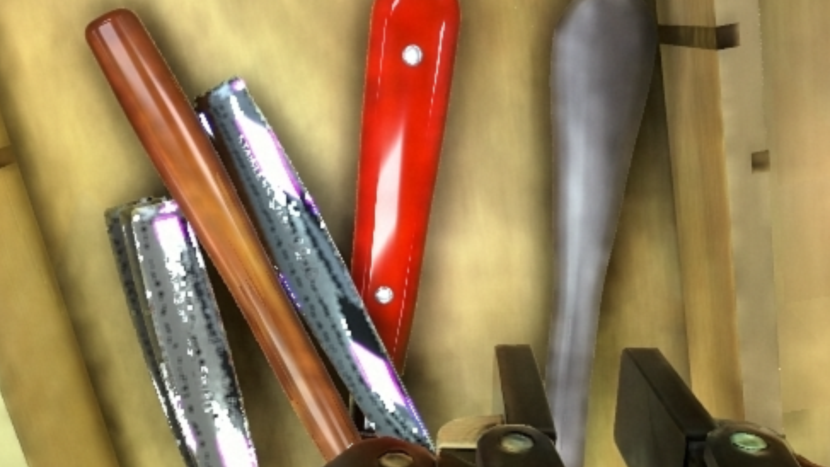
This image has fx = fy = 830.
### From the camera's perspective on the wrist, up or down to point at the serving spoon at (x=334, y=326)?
Up

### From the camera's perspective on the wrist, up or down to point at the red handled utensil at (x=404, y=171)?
Up

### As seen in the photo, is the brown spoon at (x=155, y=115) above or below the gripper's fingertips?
Above

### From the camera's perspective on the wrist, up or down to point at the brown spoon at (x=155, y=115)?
Up

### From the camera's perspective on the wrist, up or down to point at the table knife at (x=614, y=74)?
Up

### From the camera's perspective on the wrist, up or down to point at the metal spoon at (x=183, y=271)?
Up

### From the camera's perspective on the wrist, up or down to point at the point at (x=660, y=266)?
Up

